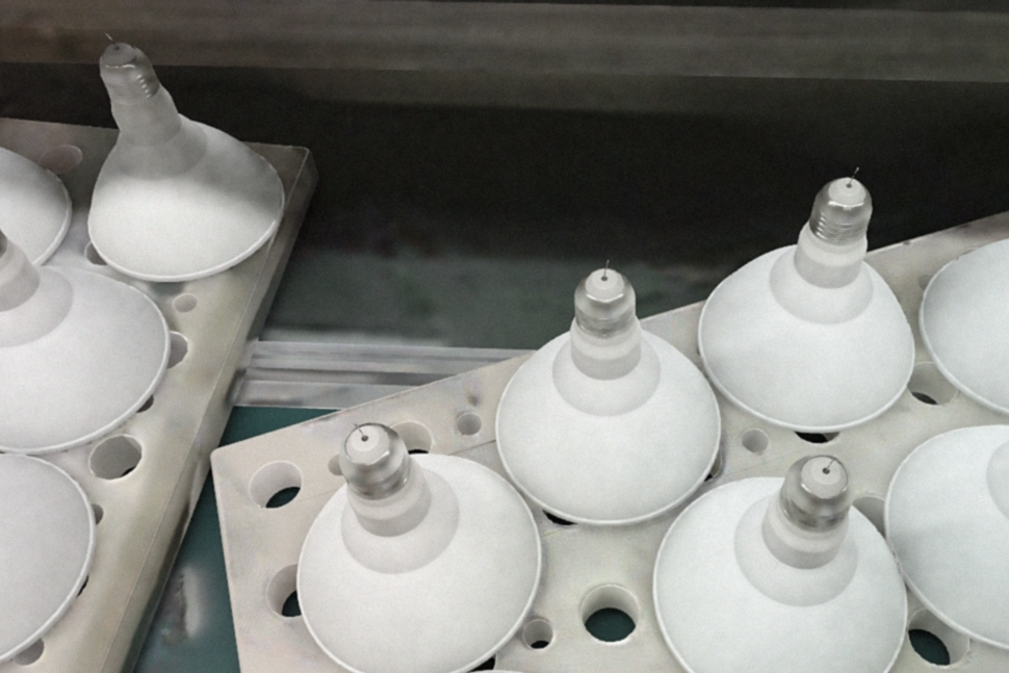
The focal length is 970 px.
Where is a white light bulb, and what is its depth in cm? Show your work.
Pixel: (581, 436)
Edges: (514, 483), (680, 352)
Span in pixels = √((680 − 514)² + (483 − 352)²) = 211 px
Physical span ≈ 10.8 cm
Distance from the camera = focal length × physical span ÷ span in pixels = 970 × 10.8 ÷ 211 = 49.6 cm
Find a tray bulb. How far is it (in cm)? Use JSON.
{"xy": [20, 385], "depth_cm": 49.6}
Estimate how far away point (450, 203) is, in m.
0.676
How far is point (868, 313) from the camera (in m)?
0.494
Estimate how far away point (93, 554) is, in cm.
48.3
